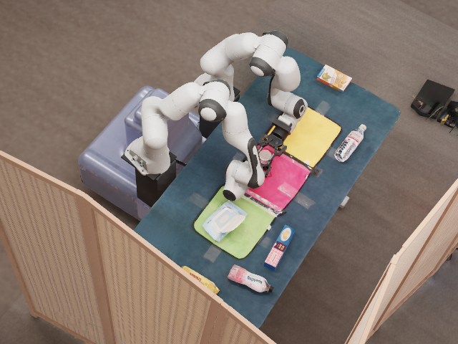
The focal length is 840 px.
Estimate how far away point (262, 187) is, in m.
3.976
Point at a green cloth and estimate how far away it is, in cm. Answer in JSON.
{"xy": [239, 246], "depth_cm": 381.4}
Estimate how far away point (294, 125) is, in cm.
403.2
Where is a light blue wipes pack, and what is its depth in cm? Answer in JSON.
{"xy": [222, 223], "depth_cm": 383.1}
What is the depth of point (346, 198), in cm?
475.6
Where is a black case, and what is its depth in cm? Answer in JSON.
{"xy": [436, 99], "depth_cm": 512.4}
